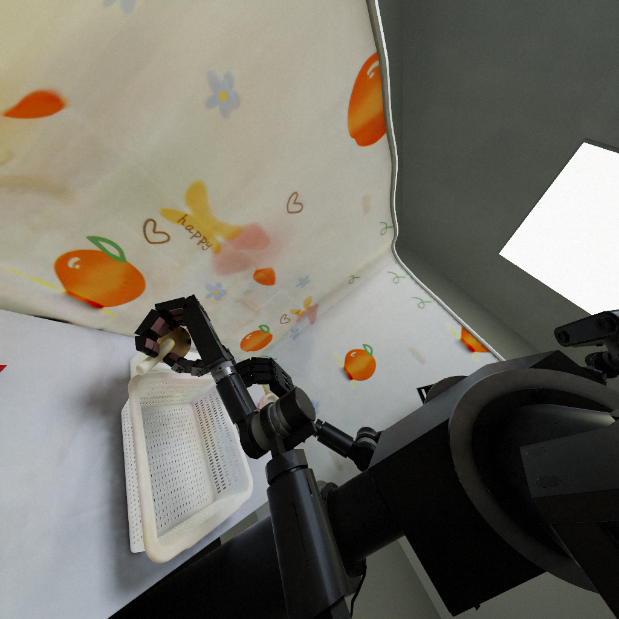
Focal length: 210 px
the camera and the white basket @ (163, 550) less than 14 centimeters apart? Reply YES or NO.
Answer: NO
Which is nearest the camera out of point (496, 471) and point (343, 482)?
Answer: point (496, 471)
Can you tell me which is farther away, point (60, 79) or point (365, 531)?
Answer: point (365, 531)
